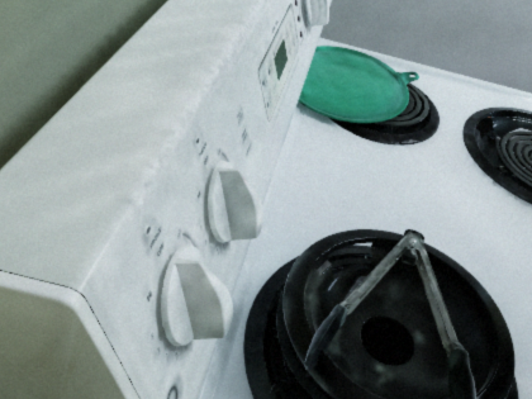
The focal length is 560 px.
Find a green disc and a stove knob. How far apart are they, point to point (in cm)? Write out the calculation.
Green disc: pixel (337, 71), depth ≈ 85.5 cm
Stove knob: pixel (183, 310), depth ≈ 28.0 cm
Offset across the image ≈ 20.8 cm
Depth offset = 85.5 − 28.0 = 57.5 cm
Straight-line distance = √(offset across the image² + depth offset²) = √(20.8² + 57.5²) = 61.1 cm
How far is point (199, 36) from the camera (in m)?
0.39
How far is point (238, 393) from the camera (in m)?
0.44
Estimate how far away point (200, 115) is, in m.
0.33
